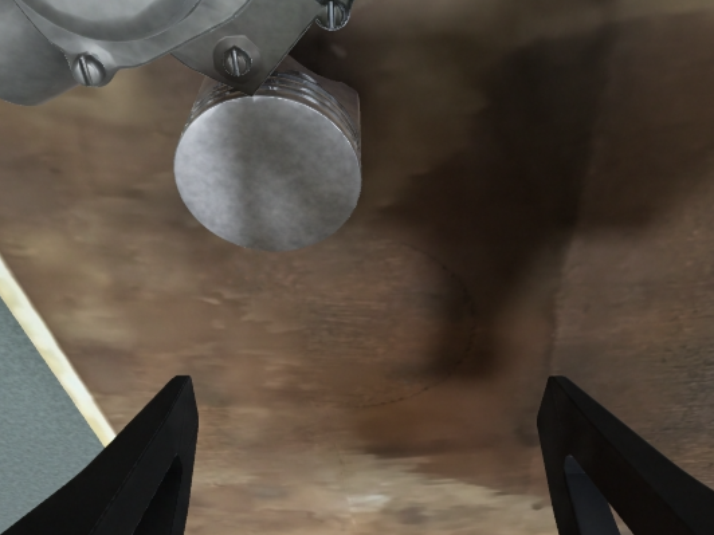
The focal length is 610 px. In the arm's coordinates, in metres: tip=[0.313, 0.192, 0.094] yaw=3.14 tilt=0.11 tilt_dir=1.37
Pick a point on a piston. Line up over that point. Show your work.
Piston: at (234, 165)
Where the gripper would land: (361, 133)
Offset right in the picture ≈ -0.035 m
Offset up in the picture ≈ 0.012 m, ignoring height (the point only appears below the landing spot because of the viewpoint)
Picture right, in the arm's axes = (cos(yaw), sin(yaw)) = (cos(3.14), sin(3.14)) = (-1.000, 0.002)
Picture up, in the arm's axes = (-sin(yaw), cos(yaw)) = (-0.002, -1.000)
Move = offset right × picture right + offset up × picture up = -0.035 × (-1.000, 0.002) + 0.012 × (-0.002, -1.000) = (0.035, -0.012) m
Target = tip + move = (0.313, 0.192) + (0.035, -0.012) = (0.348, 0.180) m
Length of the move = √(0.035² + (-0.012)²) = 0.037 m
Lined up before the move (within 0.02 m)? 0.037 ≥ 0.02, so no
